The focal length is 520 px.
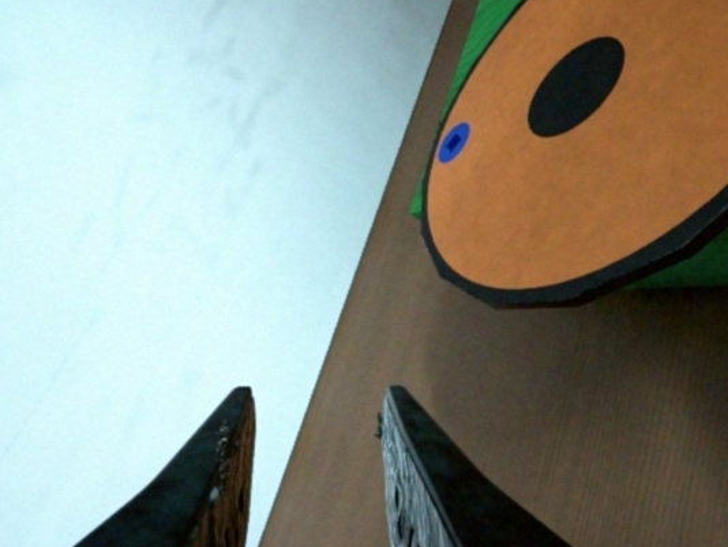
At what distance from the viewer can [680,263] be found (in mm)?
187

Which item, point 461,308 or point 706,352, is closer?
point 706,352

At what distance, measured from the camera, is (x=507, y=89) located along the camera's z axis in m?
0.190

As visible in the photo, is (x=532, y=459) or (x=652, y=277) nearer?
(x=652, y=277)

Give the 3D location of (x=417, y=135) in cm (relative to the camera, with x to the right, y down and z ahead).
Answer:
(4.7, -12.2, 46.0)

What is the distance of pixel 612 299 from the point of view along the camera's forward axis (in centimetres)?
23.0

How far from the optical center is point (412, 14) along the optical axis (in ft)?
1.617

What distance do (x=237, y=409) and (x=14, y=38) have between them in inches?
14.62

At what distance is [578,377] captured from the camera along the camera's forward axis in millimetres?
229

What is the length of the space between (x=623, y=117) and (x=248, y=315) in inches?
12.56

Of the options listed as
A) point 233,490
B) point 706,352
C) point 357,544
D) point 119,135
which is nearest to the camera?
point 233,490

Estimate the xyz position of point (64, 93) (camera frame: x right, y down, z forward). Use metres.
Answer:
(-0.204, -0.123, 0.347)

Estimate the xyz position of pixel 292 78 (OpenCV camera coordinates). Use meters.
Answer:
(-0.060, -0.162, 0.430)

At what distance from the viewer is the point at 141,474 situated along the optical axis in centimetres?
36.3

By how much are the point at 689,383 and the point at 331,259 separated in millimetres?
294

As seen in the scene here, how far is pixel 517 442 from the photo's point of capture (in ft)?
0.792

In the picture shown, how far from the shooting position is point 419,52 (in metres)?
0.495

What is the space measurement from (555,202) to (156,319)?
0.308 meters

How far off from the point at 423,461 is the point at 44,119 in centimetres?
37.3

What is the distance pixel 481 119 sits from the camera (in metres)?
0.196

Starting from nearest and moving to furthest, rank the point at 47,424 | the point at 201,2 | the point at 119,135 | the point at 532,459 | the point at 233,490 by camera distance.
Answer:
the point at 233,490, the point at 532,459, the point at 47,424, the point at 119,135, the point at 201,2

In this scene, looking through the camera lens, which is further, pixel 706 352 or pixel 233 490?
pixel 706 352

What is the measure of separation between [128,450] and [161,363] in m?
0.063
